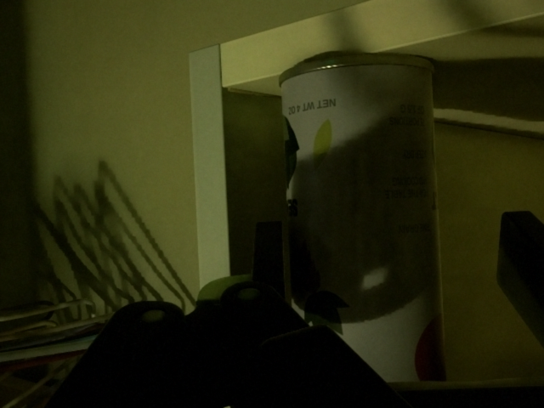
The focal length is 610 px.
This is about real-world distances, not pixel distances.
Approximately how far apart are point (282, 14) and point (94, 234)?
45.0 centimetres

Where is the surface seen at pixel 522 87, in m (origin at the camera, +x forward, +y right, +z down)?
(0.206, 0.084, -0.039)

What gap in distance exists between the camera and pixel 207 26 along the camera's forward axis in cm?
74.8

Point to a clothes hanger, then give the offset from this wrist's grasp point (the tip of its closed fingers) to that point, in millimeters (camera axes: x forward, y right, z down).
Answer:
(92,319), offset (617, -263, 136)

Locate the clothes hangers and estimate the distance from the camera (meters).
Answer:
(69, 348), 0.663 meters

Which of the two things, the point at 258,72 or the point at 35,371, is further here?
the point at 35,371

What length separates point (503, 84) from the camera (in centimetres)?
19.8

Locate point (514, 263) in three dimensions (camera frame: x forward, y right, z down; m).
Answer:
(0.154, 0.061, 0.015)

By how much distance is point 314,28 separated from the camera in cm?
15.7

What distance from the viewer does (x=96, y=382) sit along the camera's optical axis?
9.7 centimetres

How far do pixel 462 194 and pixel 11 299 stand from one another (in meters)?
0.982

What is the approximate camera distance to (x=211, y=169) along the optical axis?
18.2 centimetres

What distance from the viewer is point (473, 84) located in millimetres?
195

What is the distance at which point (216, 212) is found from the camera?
181 mm

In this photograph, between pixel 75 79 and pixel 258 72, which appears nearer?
pixel 258 72

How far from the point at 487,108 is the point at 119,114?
69.3 cm

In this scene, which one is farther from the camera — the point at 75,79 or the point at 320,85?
the point at 75,79

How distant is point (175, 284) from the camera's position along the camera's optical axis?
0.810 metres
